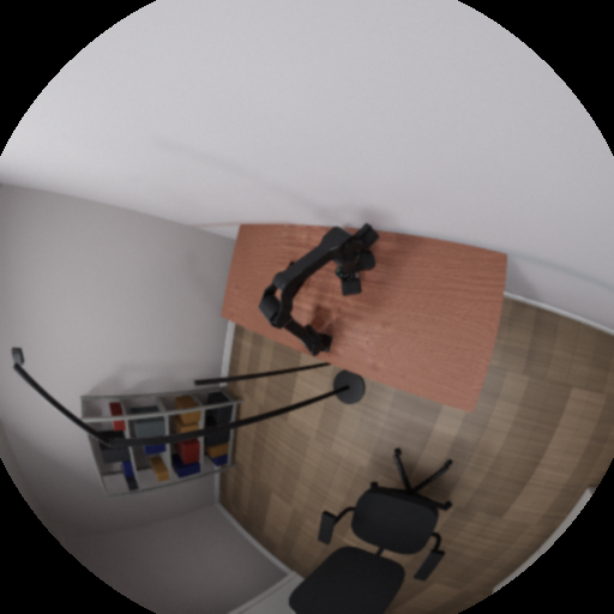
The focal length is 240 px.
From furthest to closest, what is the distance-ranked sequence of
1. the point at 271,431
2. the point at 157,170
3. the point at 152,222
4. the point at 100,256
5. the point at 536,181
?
the point at 271,431, the point at 152,222, the point at 100,256, the point at 157,170, the point at 536,181

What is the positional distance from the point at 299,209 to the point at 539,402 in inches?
65.00

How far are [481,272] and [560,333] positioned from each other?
96.4 centimetres

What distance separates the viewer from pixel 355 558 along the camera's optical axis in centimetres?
74.5

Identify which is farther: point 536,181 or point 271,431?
point 271,431

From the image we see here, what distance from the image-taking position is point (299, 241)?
1058 millimetres

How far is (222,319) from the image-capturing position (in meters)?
2.441

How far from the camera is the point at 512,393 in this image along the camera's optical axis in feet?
3.056

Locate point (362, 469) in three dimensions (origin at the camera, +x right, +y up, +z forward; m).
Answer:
(0.424, -1.237, 1.465)

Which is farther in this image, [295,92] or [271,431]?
[271,431]

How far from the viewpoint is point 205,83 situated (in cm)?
21.7

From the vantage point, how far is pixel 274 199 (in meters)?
0.781

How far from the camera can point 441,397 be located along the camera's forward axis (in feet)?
2.036

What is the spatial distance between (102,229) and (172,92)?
1.817 m

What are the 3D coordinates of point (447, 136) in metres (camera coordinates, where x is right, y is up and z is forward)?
(0.202, 0.245, 0.232)

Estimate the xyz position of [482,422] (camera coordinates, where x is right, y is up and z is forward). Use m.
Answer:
(1.056, -0.696, 1.019)

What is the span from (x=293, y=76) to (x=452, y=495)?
2.037m

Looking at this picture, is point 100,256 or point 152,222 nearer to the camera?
point 100,256

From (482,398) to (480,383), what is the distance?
0.786m

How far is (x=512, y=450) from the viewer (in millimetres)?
845

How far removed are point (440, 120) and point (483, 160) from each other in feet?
0.336

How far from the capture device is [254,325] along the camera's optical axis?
47.29 inches

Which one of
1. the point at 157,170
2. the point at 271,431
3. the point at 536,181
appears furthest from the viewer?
the point at 271,431
